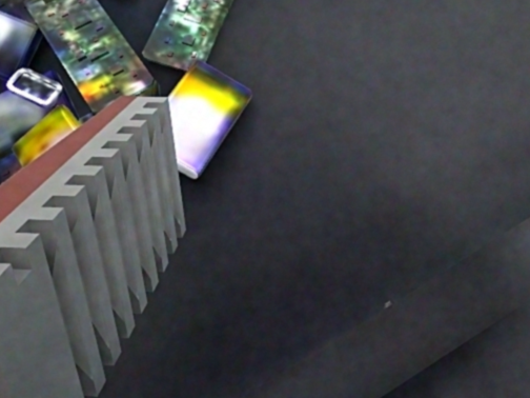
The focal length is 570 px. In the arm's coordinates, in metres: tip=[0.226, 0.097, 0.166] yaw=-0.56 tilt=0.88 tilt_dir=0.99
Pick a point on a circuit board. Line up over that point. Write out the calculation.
Circuit board: at (93, 64)
Where the gripper would land: (352, 288)
Offset right in the image ≈ -0.075 m
Offset up in the image ≈ 0.057 m
Image right, in the arm's axes = (cos(yaw), sin(yaw)) = (cos(-0.56), sin(-0.56)) = (0.847, -0.531)
Image up, in the arm's axes = (-sin(yaw), cos(yaw)) = (0.531, 0.847)
Move = offset right × image right + offset up × image up = -0.075 × (0.847, -0.531) + 0.057 × (0.531, 0.847) = (-0.033, 0.088) m
Target = tip + move = (0.226, 0.097) + (-0.033, 0.088) = (0.193, 0.185) m
Distance to move = √((-0.033)² + 0.088²) = 0.094 m
Lined up already (within 0.02 m)? 0.094 ≥ 0.02, so no
